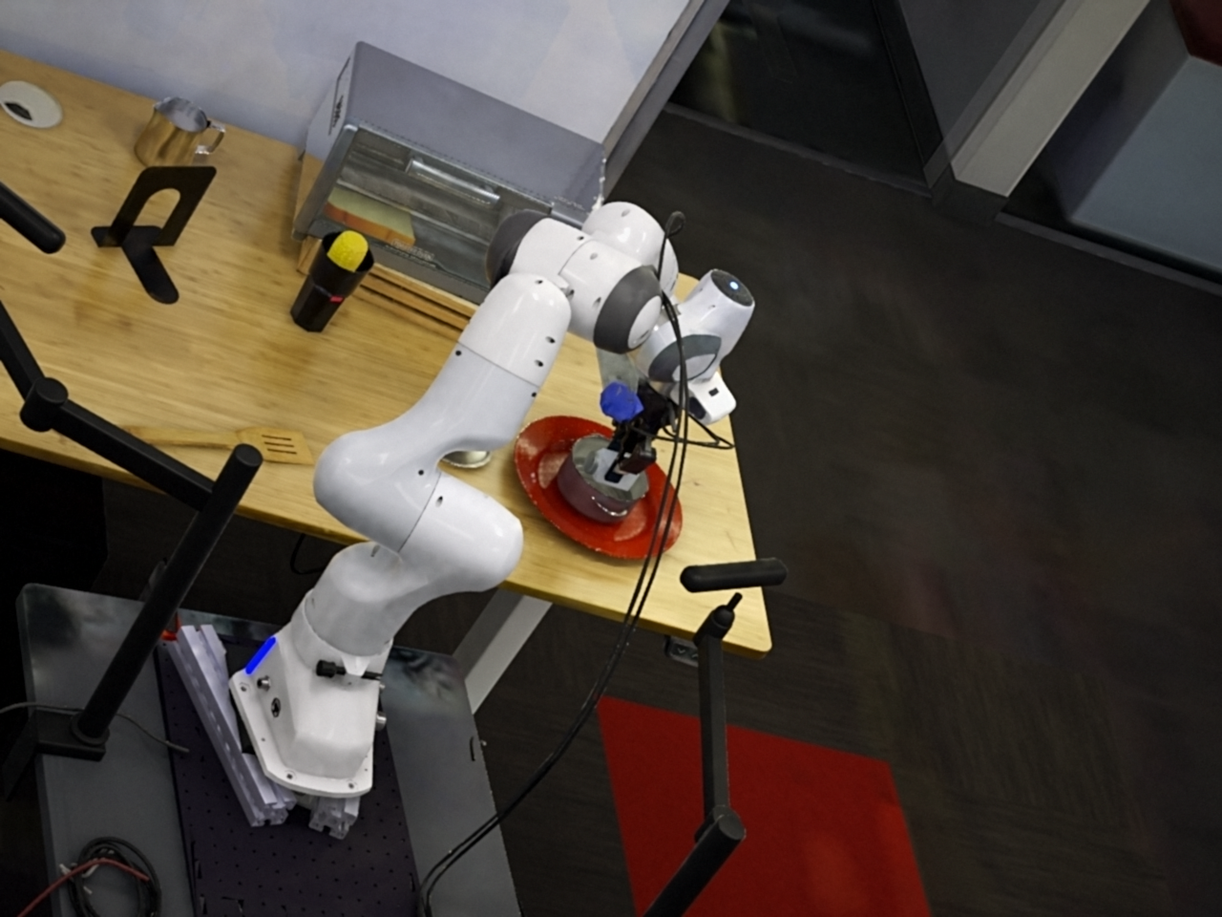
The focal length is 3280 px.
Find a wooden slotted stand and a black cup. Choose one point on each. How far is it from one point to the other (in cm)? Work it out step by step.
Wooden slotted stand: at (404, 307), depth ≈ 452.8 cm
Black cup: at (305, 309), depth ≈ 439.2 cm
Difference across the image ≈ 12.3 cm
Depth difference = 452.8 - 439.2 = 13.6 cm
Distance = √(difference across the image² + depth difference²) = √(12.3² + 13.6²) = 18.3 cm
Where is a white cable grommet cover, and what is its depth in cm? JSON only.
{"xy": [43, 104], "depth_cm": 447.4}
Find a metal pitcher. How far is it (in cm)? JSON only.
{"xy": [186, 127], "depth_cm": 452.7}
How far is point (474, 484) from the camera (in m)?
4.363
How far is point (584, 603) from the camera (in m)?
4.311
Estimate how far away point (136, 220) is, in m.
4.316
